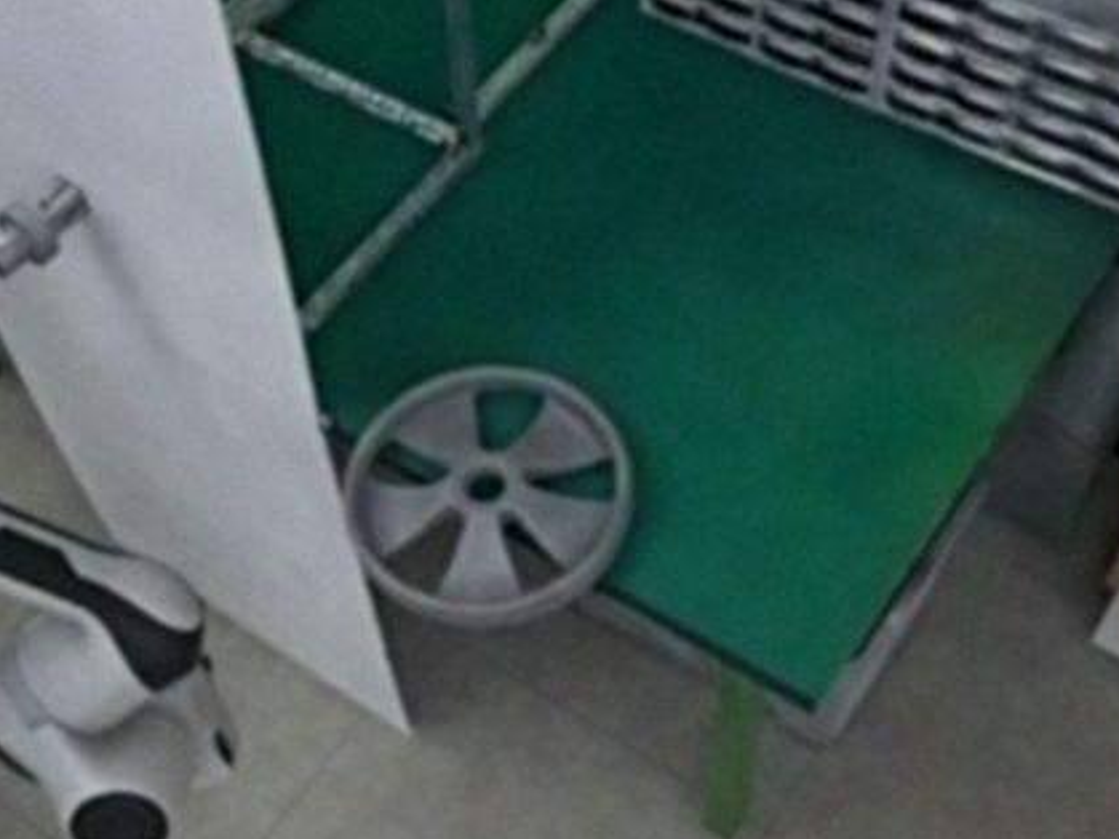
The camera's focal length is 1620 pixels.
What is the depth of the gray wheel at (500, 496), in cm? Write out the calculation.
Physical size ≈ 29.4 cm
Edge pixels: (341, 496), (632, 496)
Apparent size = 632 - 341 = 291 px
Distance from the camera = focal length × physical size / apparent size = 1620 × 29.4 / 291 = 163.7 cm
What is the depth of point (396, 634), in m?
2.554
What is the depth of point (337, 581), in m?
2.102
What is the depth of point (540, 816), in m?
2.377
